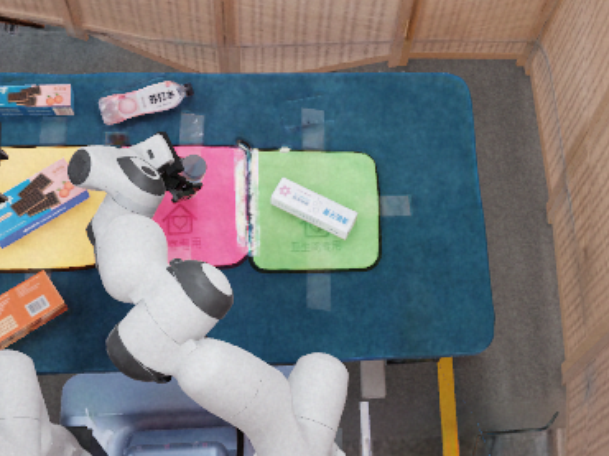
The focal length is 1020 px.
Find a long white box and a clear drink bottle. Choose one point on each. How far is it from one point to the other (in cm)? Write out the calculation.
Long white box: at (341, 219), depth ≈ 228.2 cm
Clear drink bottle: at (130, 101), depth ≈ 231.7 cm
Difference across the image ≈ 55.1 cm
Depth difference = 231.7 - 228.2 = 3.5 cm
Distance = sqrt(difference across the image^2 + depth difference^2) = sqrt(55.1^2 + 3.5^2) = 55.2 cm
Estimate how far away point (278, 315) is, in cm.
221.3
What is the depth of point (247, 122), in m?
2.401
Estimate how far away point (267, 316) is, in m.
2.207
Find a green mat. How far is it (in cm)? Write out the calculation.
Position in the image: (353, 176)
Edge pixels: (249, 149), (369, 269)
Apparent size = sqrt((369 - 249)^2 + (269 - 149)^2) = 170 px
True size ≈ 39.8 cm
Depth = focal length * true size / apparent size = 1020 * 39.8 / 170 = 238.8 cm
